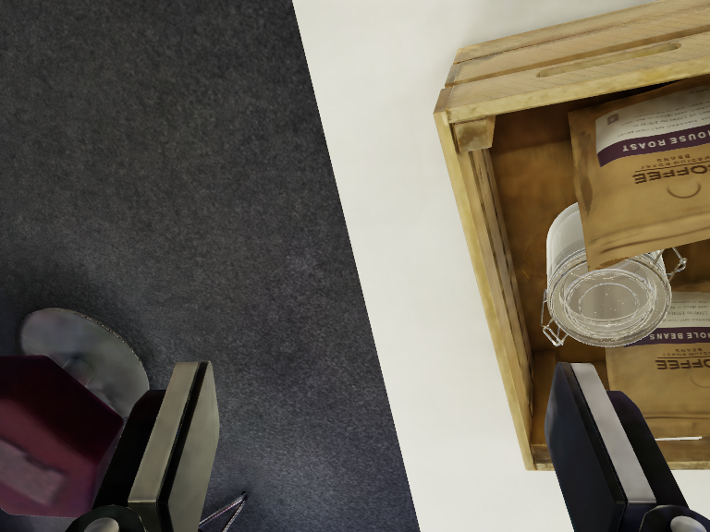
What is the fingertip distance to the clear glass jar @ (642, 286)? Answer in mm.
Straight-line range from the fingertips to the clear glass jar @ (642, 286): 423 mm.
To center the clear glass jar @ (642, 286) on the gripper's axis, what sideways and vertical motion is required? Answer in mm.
The in-plane displacement from the gripper axis to the clear glass jar @ (642, 286) amounts to 216 mm to the right and 183 mm down.
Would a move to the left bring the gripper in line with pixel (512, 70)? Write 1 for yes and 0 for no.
0
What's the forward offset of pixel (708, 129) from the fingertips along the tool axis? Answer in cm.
Pixel (708, 129) lies ahead of the gripper tips, along the gripper axis, by 31.8 cm.
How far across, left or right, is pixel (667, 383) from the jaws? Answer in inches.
The horizontal offset in the image from the tool tip to pixel (667, 383) is 9.2 in to the right.
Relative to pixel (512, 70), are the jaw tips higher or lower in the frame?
In the frame, the jaw tips appear lower than pixel (512, 70).
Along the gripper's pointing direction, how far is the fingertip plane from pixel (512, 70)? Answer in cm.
The approach depth from the fingertips to pixel (512, 70) is about 34.9 cm.
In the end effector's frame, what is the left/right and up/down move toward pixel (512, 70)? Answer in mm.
To line the gripper up with pixel (512, 70) in its own frame, it should move 104 mm to the right and 27 mm down.
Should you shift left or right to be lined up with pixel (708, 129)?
Relative to my fingers, pixel (708, 129) is on my right.
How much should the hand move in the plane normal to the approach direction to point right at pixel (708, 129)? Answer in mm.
To center pixel (708, 129) on the tool axis, the gripper moves 234 mm to the right and 58 mm down.
